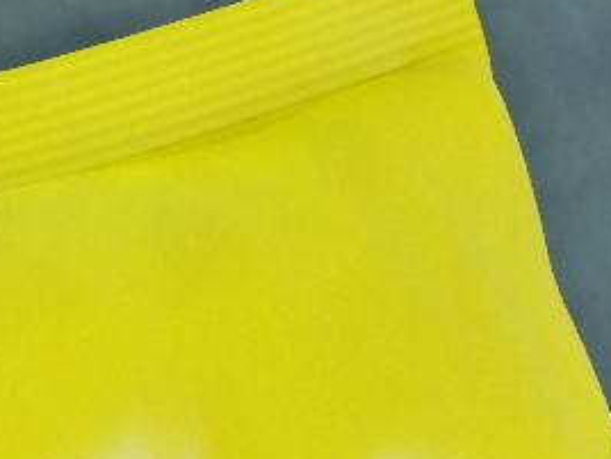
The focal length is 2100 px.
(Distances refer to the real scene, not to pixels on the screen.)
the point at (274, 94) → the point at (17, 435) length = 75 millimeters
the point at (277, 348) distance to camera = 157 millimeters
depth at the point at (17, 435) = 142 millimeters
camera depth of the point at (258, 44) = 211 millimeters
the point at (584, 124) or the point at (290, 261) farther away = The point at (584, 124)
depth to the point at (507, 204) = 201 millimeters
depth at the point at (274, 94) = 209 millimeters
